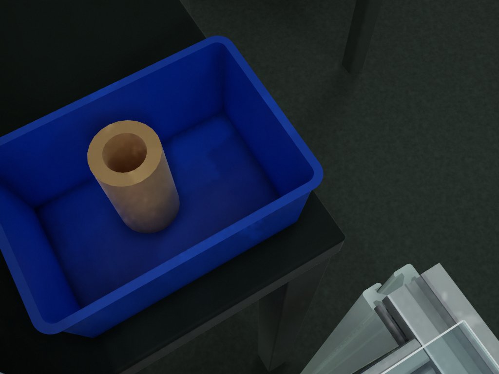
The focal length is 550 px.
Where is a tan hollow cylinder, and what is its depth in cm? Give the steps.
Location: (124, 175)
Endpoints: (102, 189), (168, 165)
Size in pixels = √((168 − 102)² + (189 − 165)²) = 70 px
Real size ≈ 3.8 cm
Depth = focal length × real size ÷ size in pixels = 550 × 3.8 ÷ 70 = 29.9 cm
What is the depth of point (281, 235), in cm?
35.9
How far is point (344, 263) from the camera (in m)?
1.11
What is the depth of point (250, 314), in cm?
107.2
